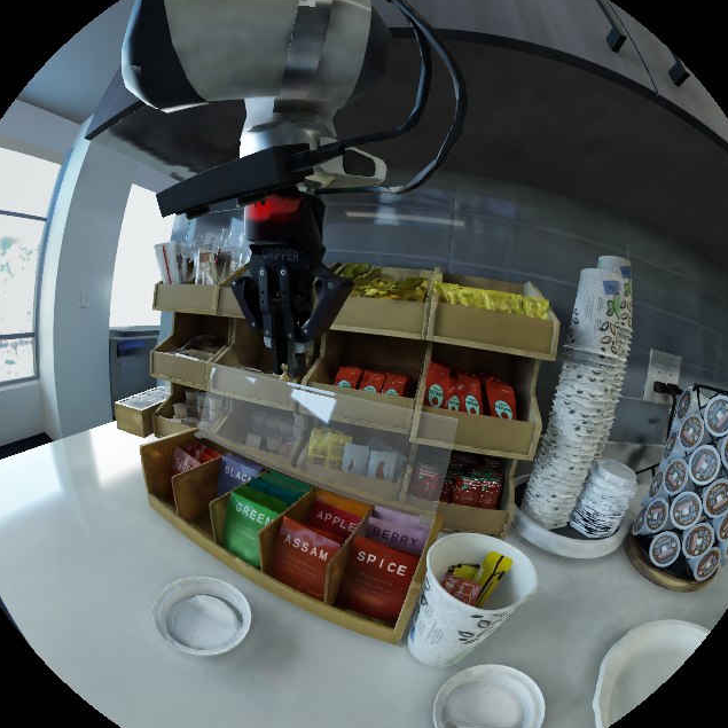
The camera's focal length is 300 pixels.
How much farther from the camera is the wooden tea box located at <305, 432> than the white lid located at <178, 608>?
(A) 11.1in
(B) 20.7in
(C) 6.0in
Answer: C
How much farther from the camera is point <209, 440> than the paper cup located at <447, 617>?
(A) 4.7in
(B) 9.4in
Answer: B
How much farther from the camera is point <217, 337> than point <537, 167>?
(A) 5.3in
(B) 2.4in
(C) 3.6in
(D) 7.9in
Answer: D
How much farther from the camera is point <705, 352> than point <523, 441>?
(A) 2.8in
(B) 0.3in
(C) 1.3in
(D) 0.6in
Answer: A
